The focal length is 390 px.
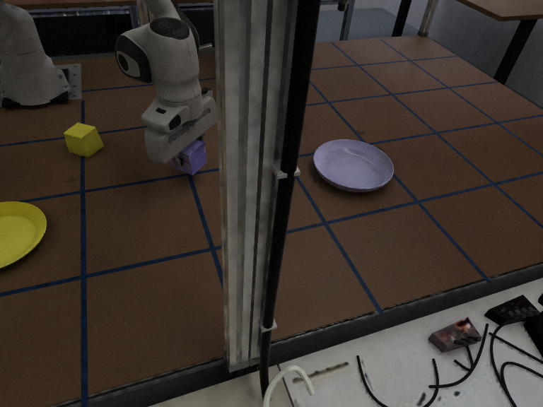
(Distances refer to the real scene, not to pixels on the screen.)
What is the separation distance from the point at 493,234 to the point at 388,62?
907 millimetres

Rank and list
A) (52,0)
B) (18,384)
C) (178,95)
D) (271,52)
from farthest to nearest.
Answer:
(52,0), (178,95), (18,384), (271,52)

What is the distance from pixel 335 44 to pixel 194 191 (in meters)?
1.06

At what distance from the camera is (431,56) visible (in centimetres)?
160.6

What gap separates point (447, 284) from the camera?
2.511 feet

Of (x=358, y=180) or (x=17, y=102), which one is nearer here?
(x=358, y=180)

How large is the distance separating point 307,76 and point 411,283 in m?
0.60

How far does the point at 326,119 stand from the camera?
46.69 inches

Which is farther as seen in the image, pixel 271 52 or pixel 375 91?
pixel 375 91

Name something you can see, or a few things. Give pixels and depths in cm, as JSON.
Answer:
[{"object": "yellow block", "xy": [75, 140], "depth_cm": 94.9}, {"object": "light purple plate", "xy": [358, 160], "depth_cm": 103.7}, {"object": "small hub", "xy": [443, 341], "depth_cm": 72.2}]

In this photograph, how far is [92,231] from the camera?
80.4cm

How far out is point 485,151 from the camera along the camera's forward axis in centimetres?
111.7

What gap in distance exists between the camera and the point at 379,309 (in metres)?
0.71

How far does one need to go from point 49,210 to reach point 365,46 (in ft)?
4.48

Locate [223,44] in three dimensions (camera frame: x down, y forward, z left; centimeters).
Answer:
(-10.8, 26.4, 3.3)

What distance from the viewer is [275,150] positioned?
35.1cm

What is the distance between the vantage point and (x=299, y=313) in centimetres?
69.7

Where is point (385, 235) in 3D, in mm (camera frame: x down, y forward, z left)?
(70, 850, -250)
